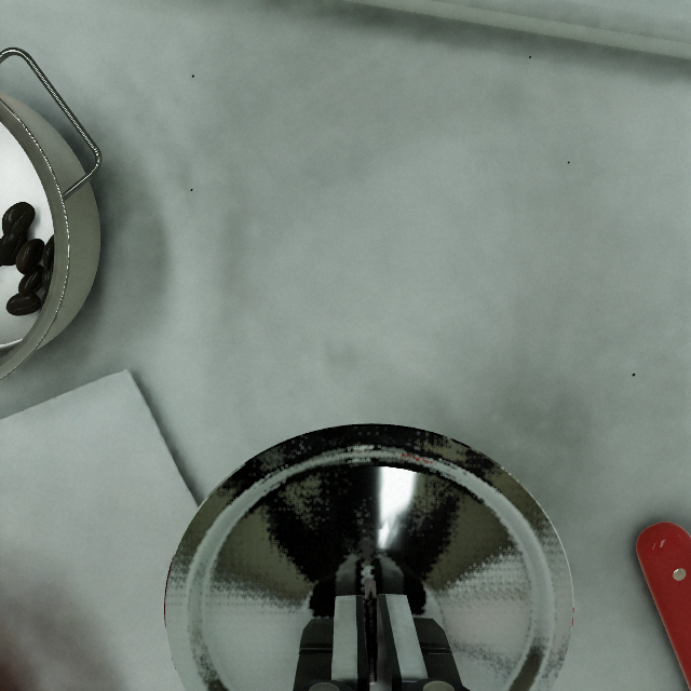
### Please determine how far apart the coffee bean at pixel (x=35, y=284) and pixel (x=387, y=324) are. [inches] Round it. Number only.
4

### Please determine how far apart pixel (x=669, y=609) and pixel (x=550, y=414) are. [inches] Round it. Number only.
3

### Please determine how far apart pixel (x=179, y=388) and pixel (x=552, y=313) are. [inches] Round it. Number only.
5

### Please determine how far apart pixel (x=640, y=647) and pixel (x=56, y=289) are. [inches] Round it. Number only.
9

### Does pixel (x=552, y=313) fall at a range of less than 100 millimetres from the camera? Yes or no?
no

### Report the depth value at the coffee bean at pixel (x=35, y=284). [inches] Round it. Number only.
9

